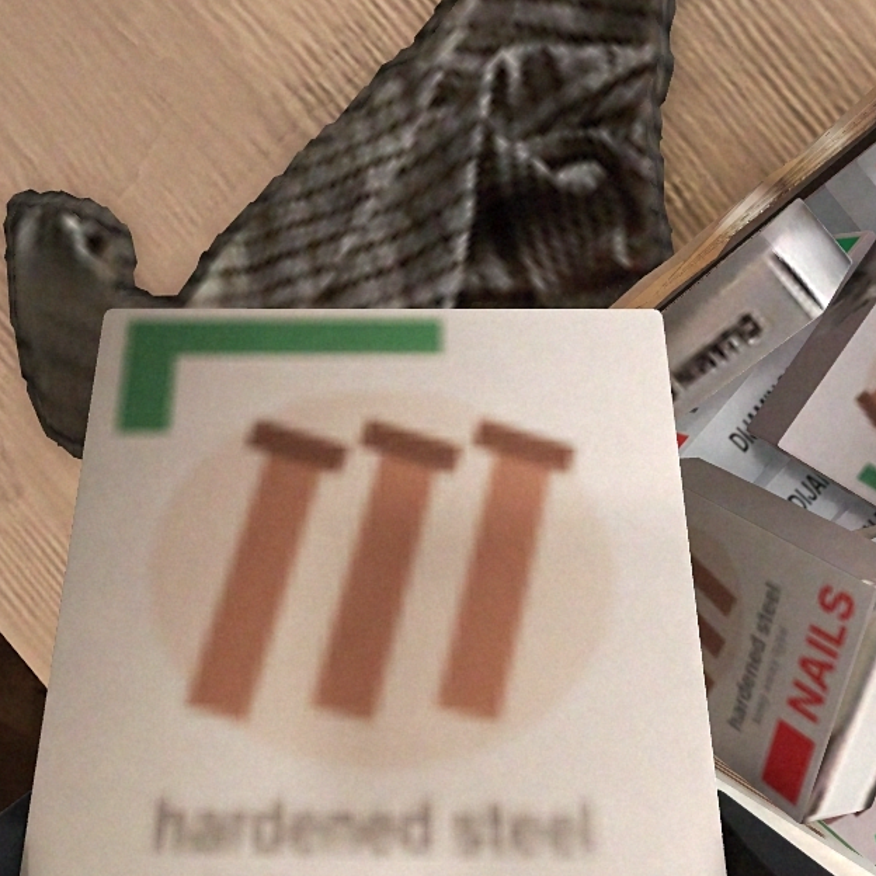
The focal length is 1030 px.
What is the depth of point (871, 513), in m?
0.32
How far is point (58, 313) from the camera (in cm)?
41.9
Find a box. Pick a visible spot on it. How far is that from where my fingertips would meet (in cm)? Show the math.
Where the fingertips would meet: pixel (372, 829), depth ≈ 11.5 cm
Box: pixel (458, 788), depth ≈ 10.1 cm
Forward = object depth - fingertip depth = 10.1 - 11.5 = -1.4 cm
Right of the fingertips ≈ 0.8 cm
Down from the fingertips ≈ -0.8 cm
Straight-line distance = sqrt(forward^2 + right^2 + down^2) = sqrt((-1.4)^2 + 0.8^2 + (-0.8)^2) = 1.8 cm
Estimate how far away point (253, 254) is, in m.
0.41
